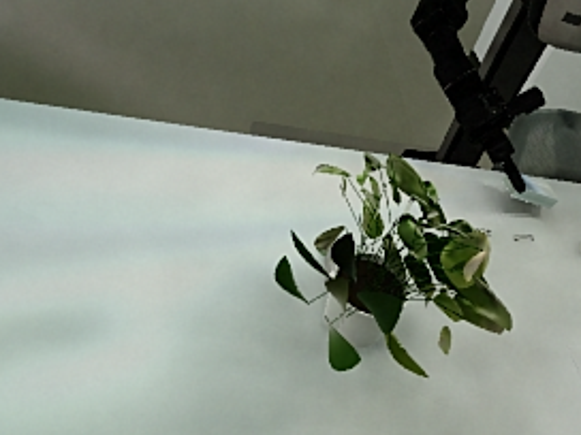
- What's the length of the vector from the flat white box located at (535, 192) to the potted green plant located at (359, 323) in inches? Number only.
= 26.1
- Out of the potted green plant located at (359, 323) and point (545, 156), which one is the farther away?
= point (545, 156)
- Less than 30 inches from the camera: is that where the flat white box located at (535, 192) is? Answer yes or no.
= No.
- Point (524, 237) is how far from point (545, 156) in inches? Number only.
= 13.6
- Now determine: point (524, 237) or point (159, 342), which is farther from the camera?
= point (524, 237)
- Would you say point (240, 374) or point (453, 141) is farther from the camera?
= point (453, 141)
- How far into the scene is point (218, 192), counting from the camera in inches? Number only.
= 38.9
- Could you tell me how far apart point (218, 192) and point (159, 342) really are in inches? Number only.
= 14.9
